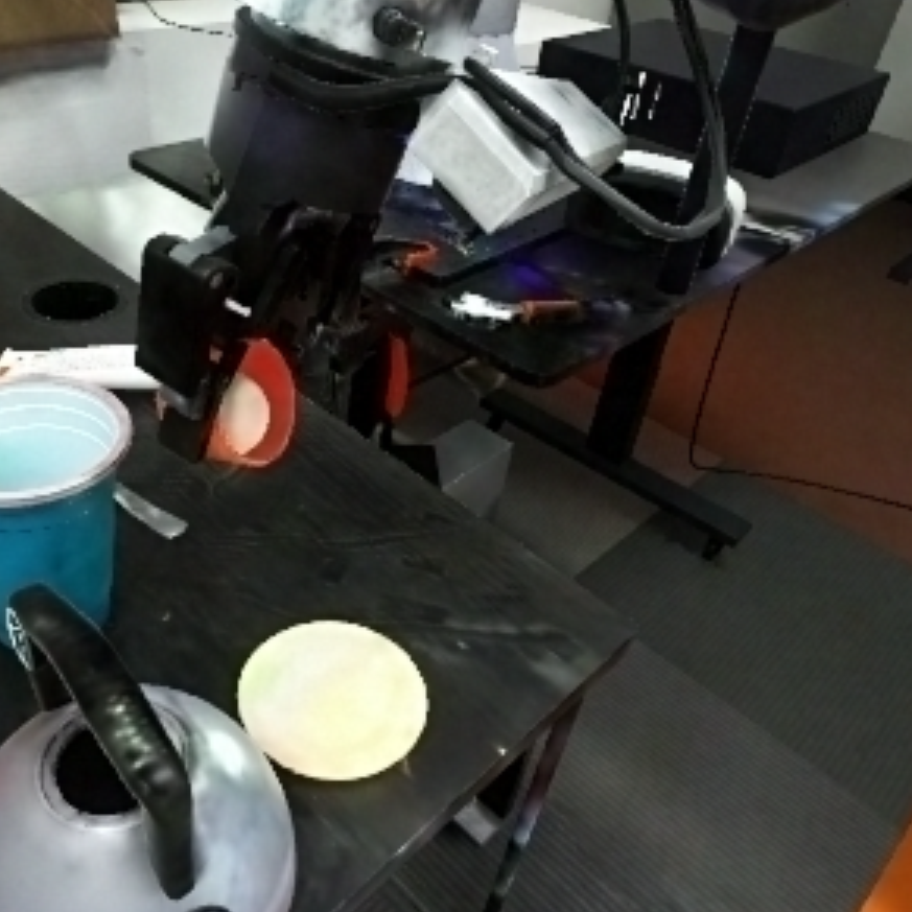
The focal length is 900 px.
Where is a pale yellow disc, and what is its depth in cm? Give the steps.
Location: (355, 675)
Opposite edges: (238, 700), (425, 700)
Size in pixels = 425 - 238 = 187 px
Actual size ≈ 9.5 cm
Distance = focal length × actual size / size in pixels = 900 × 9.5 / 187 = 45.7 cm
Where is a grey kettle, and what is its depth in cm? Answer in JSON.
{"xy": [73, 854], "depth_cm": 29.8}
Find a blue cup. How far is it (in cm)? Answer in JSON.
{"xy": [29, 440], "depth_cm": 47.1}
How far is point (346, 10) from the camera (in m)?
0.279
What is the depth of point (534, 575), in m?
0.552
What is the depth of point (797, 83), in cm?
120.9
